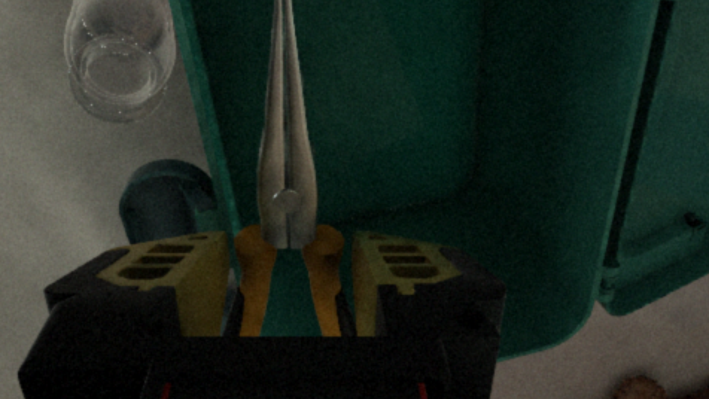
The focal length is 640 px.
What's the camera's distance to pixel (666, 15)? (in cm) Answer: The range from the camera to pixel (666, 15) is 22.8 centimetres.
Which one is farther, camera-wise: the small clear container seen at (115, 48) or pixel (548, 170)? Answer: Comparing pixel (548, 170) and the small clear container seen at (115, 48), the more distant object is pixel (548, 170).
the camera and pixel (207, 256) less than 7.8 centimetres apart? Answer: No.
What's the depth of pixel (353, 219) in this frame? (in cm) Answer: Pixel (353, 219) is at a depth of 39.2 centimetres.
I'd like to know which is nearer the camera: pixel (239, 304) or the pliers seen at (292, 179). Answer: Of the two, pixel (239, 304) and the pliers seen at (292, 179), the one nearest the camera is the pliers seen at (292, 179).
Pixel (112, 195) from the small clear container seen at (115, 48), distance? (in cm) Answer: The Euclidean distance from pixel (112, 195) to the small clear container seen at (115, 48) measures 14.0 centimetres.
